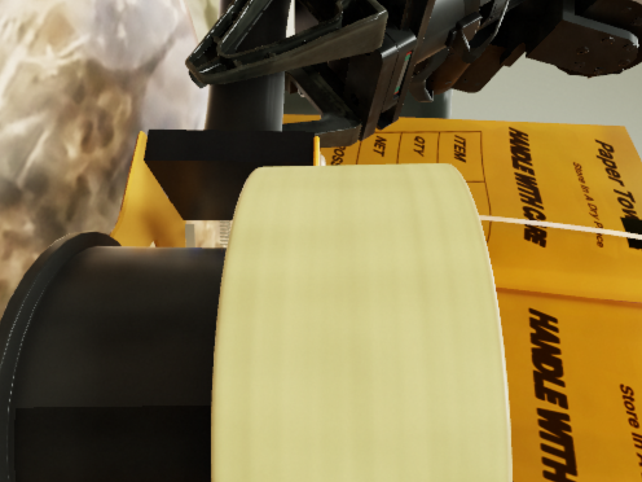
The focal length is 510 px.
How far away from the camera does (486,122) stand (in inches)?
49.32

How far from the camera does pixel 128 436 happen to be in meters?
0.102

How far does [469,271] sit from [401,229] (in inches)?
0.58

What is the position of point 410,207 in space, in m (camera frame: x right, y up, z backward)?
(0.018, 0.007, -0.098)

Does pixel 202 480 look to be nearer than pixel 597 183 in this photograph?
Yes

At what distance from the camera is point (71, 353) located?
0.347 ft

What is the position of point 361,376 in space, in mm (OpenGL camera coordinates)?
(7, -22, -82)

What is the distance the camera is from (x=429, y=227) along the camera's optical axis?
3.70 inches

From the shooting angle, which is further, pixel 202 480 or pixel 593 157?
pixel 593 157

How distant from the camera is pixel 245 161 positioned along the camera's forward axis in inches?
7.20

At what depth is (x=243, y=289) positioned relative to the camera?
89 mm

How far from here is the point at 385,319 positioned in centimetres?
8.4

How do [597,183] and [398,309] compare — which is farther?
[597,183]

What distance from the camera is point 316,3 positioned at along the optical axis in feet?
0.700

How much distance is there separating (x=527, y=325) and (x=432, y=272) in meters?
0.836

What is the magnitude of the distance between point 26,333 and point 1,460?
0.078 feet

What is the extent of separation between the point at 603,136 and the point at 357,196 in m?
1.269
